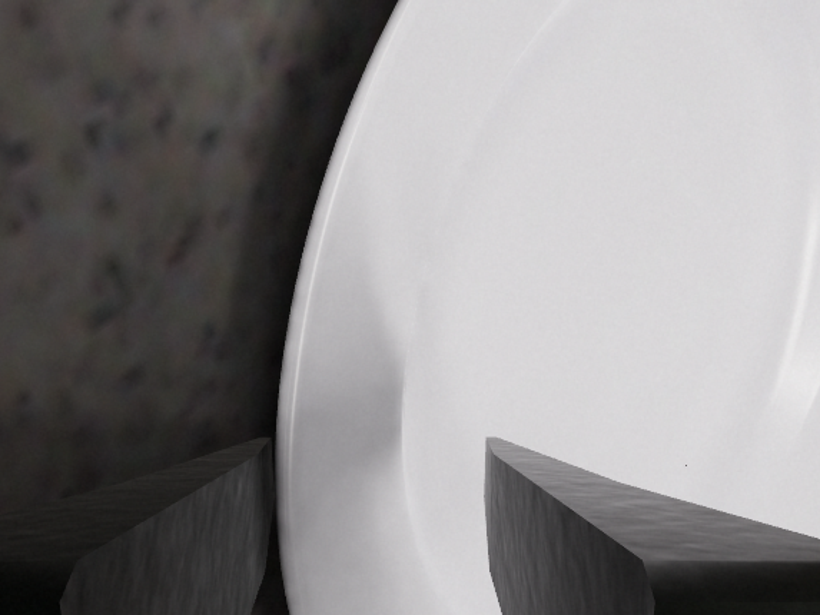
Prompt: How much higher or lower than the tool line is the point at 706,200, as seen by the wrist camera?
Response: 0.4 inches up

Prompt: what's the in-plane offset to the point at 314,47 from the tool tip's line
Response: 0.4 inches to the left / 2.1 inches up

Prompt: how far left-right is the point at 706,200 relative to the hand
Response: 2.6 inches to the right

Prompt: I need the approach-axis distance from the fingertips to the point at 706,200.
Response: around 3.5 inches

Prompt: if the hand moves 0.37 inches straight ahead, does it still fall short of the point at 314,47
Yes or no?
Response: yes

